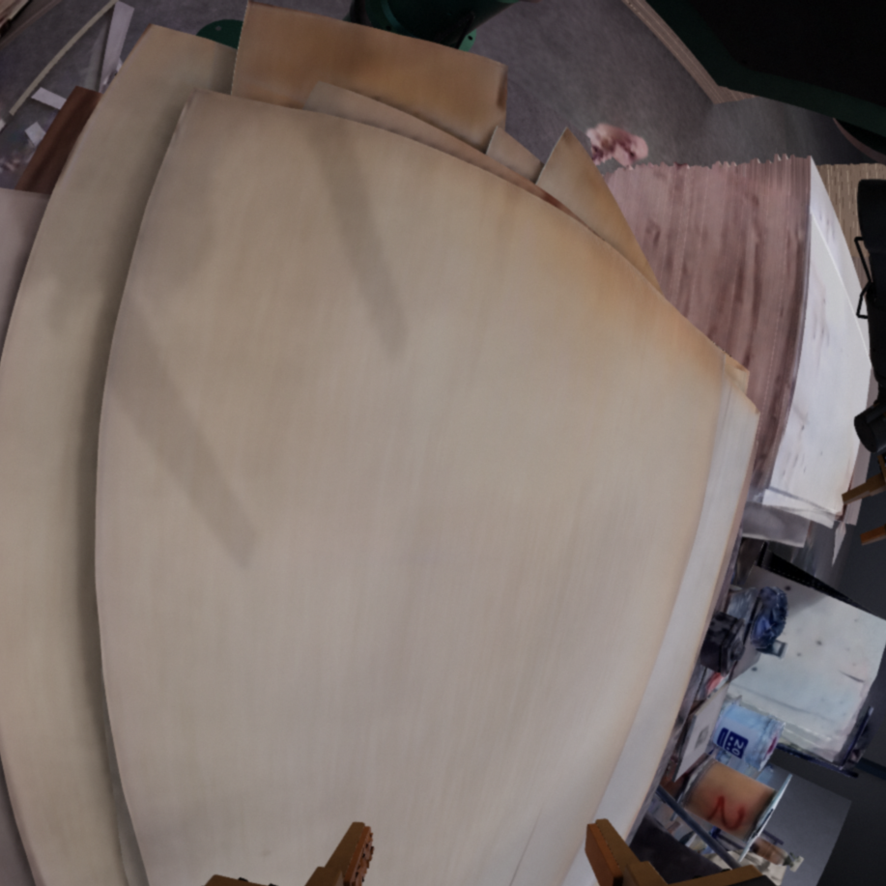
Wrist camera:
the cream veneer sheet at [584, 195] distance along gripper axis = 54 millimetres
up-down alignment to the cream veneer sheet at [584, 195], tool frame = up: 288 millimetres
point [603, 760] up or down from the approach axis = down
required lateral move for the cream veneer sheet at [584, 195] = right
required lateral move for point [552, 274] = right
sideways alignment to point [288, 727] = left: 80 millimetres
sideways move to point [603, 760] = right: 131 millimetres
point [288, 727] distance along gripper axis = 44 millimetres
